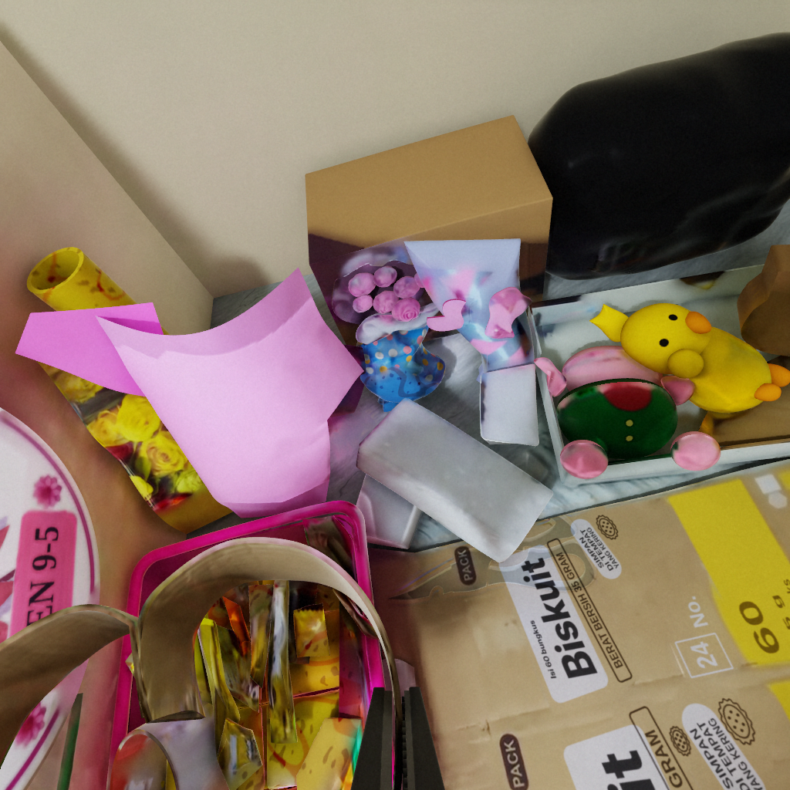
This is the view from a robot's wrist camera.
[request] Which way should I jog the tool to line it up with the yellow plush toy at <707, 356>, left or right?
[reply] right
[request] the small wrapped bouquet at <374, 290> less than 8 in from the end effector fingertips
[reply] No
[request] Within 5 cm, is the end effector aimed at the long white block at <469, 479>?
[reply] No
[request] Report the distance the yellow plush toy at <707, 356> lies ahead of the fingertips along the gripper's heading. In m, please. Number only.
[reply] 0.207
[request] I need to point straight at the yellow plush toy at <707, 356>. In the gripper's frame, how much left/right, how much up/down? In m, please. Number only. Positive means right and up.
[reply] 0.280, 0.189
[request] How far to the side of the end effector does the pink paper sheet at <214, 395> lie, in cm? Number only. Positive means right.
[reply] -13.1
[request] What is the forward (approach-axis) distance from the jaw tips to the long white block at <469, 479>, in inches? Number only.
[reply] 9.1
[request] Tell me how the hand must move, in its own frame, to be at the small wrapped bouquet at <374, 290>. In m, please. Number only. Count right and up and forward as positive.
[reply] -0.022, 0.271, 0.267
